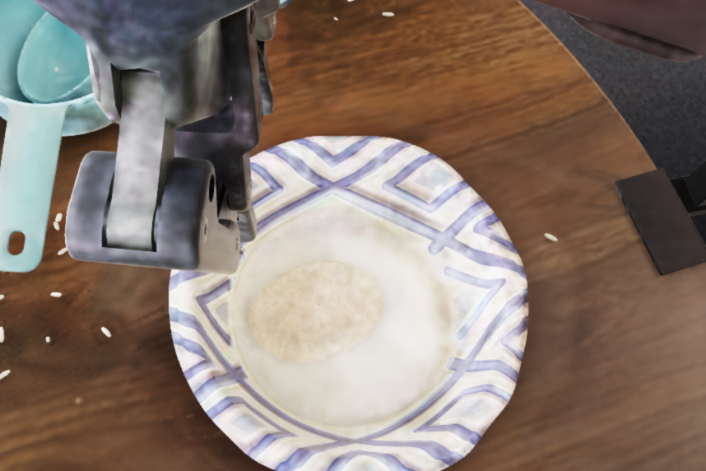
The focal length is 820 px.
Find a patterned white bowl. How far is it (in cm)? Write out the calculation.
Position in the image: (431, 238)
Edge pixels: (253, 459), (456, 171)
Span in the image = √((456 - 253)² + (459 - 171)²) = 352 px
Actual span ≈ 14.8 cm
Distance from the camera = focal length · actual span / span in the image = 820 · 14.8 / 352 = 34.5 cm
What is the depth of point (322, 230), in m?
0.38
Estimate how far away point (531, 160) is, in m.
0.40
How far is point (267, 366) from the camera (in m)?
0.36
